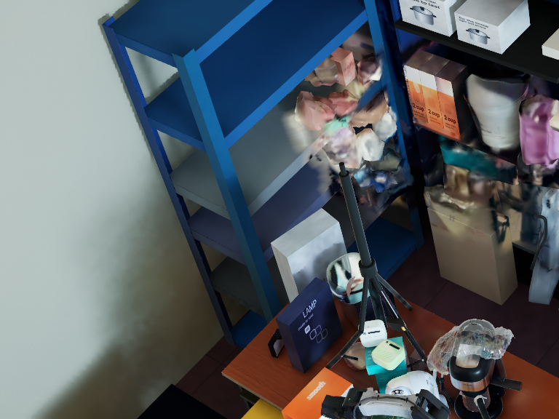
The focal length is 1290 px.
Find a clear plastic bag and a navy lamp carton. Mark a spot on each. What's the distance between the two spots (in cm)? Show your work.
Clear plastic bag: pixel (457, 343), depth: about 398.5 cm
Navy lamp carton: pixel (298, 332), depth: about 430.7 cm
Gap in the image plane: about 48.7 cm
Depth gap = 430.7 - 398.5 = 32.2 cm
Distance = sqrt(gap in the image plane^2 + depth gap^2) = sqrt(48.7^2 + 32.2^2) = 58.4 cm
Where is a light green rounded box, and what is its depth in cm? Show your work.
Location: (386, 356)
Edges: (378, 365), (398, 344)
Apparent span = sqrt((398 - 378)^2 + (365 - 344)^2) = 29 px
True span: about 9.3 cm
Distance = focal length * true span / apparent span = 1290 * 9.3 / 29 = 413.7 cm
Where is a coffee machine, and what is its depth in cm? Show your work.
Location: (478, 402)
Edges: (465, 405), (489, 403)
Apparent span = sqrt((489 - 465)^2 + (405 - 403)^2) = 24 px
True span: about 7.9 cm
Distance = focal length * true span / apparent span = 1290 * 7.9 / 24 = 424.6 cm
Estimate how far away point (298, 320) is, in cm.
428.5
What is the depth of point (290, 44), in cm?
504.9
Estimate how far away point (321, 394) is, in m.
4.210
